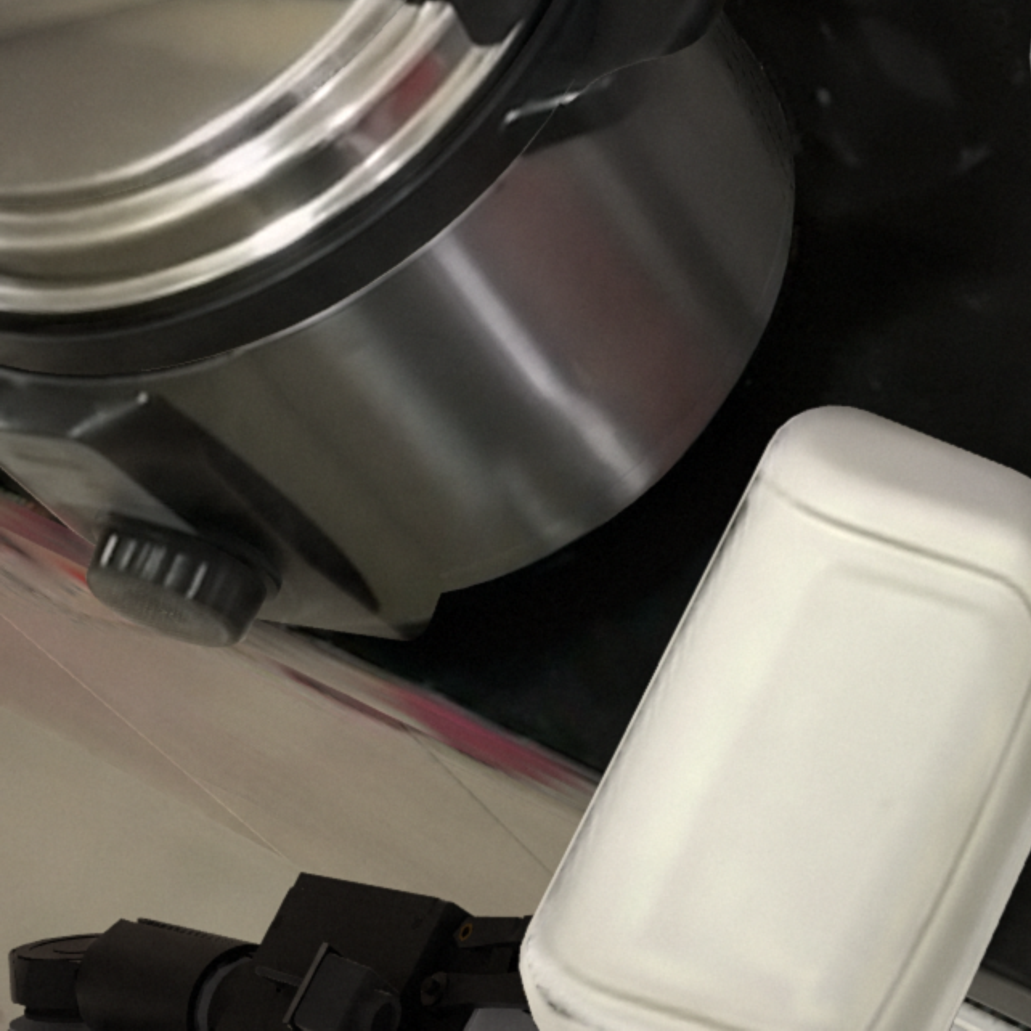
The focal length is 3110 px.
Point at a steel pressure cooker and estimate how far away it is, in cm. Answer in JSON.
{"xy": [469, 378], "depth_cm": 88.8}
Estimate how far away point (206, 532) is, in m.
0.89
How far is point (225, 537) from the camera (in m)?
0.90
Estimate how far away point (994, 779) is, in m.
0.85
